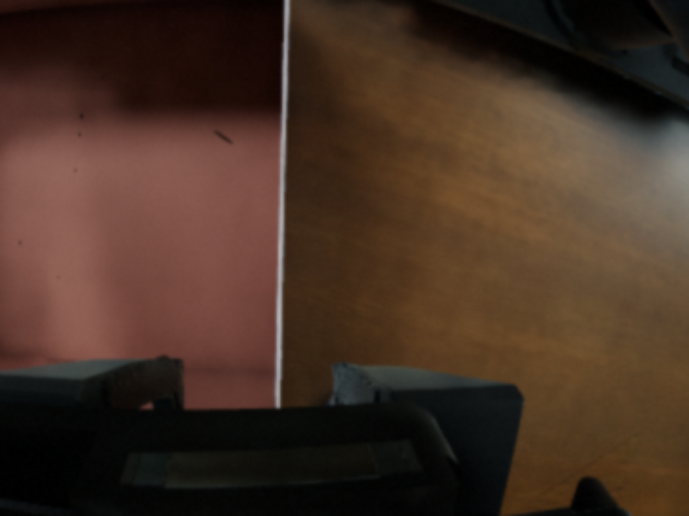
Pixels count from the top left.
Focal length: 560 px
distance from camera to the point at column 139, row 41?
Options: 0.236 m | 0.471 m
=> 0.236 m
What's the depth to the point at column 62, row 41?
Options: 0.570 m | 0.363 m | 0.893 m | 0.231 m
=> 0.231 m
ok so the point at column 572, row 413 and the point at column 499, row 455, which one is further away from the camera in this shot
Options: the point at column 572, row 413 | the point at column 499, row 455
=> the point at column 572, row 413
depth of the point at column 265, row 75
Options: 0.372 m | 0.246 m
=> 0.246 m
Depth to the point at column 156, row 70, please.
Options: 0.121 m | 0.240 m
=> 0.240 m
